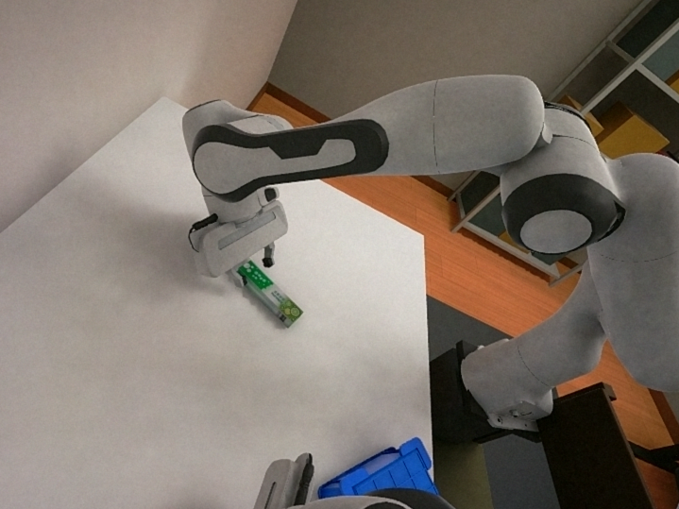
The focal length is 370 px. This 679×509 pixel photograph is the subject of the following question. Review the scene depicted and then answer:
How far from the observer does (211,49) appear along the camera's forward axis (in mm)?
1096

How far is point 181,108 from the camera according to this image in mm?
909

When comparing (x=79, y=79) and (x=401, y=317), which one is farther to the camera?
(x=401, y=317)

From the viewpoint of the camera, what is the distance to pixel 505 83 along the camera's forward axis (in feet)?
1.31

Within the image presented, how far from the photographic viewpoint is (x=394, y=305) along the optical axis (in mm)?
857

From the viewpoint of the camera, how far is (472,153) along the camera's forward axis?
41.9 cm

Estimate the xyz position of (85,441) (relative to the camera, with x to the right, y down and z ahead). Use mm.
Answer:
(-310, 228, 441)

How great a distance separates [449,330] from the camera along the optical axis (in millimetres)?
2116

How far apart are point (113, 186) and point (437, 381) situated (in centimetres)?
79.8

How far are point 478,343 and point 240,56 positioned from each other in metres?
1.91

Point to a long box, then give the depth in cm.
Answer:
(266, 293), 67.0 cm

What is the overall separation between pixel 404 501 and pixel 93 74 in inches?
28.13

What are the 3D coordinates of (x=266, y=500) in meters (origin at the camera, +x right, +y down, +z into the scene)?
(-0.078, 0.264, 0.391)

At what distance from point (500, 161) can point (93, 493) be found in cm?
60.6

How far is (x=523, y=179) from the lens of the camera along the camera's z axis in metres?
0.42

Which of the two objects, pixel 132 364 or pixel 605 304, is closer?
pixel 132 364

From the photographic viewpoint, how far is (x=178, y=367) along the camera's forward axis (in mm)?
544

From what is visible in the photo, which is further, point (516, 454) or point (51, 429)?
point (516, 454)
